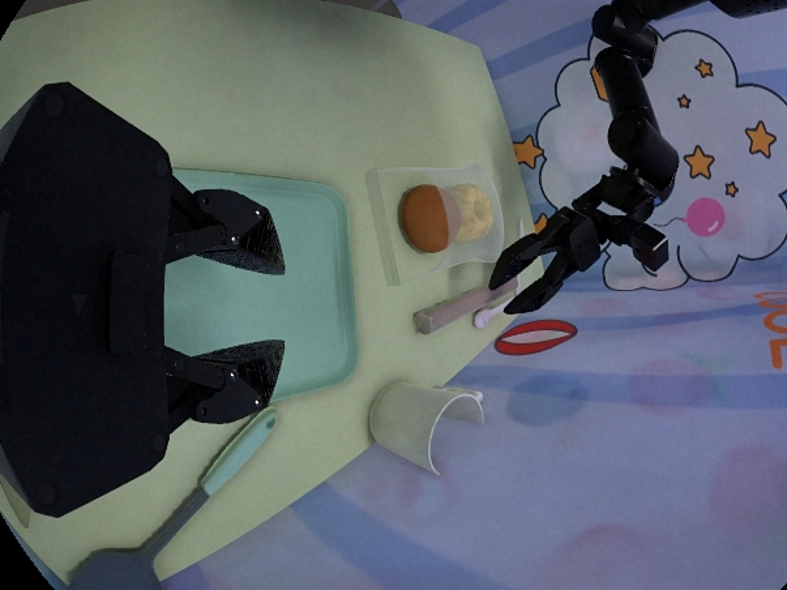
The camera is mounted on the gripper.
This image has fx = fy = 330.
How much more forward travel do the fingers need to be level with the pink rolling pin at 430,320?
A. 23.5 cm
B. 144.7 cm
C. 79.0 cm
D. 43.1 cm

A

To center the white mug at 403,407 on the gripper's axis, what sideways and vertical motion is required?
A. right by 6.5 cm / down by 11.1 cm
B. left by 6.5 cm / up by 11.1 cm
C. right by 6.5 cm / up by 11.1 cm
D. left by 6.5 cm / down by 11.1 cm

A

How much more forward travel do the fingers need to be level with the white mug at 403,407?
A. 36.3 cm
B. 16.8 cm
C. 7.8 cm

B

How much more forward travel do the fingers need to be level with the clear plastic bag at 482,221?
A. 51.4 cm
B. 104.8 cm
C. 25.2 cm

C

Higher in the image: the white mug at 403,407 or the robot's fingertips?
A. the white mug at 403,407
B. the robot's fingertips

B

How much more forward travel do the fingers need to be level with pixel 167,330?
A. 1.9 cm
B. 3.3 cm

B

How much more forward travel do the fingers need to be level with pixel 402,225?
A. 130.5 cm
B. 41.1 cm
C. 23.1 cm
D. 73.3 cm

C

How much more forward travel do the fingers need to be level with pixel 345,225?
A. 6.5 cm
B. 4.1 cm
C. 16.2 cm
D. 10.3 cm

C

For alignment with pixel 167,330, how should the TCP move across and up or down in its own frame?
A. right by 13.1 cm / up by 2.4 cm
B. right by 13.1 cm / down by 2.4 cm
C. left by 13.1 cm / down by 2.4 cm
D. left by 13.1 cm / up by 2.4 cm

C

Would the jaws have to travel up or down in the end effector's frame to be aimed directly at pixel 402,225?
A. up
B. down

A

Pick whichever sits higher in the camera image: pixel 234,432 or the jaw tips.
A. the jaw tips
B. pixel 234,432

A

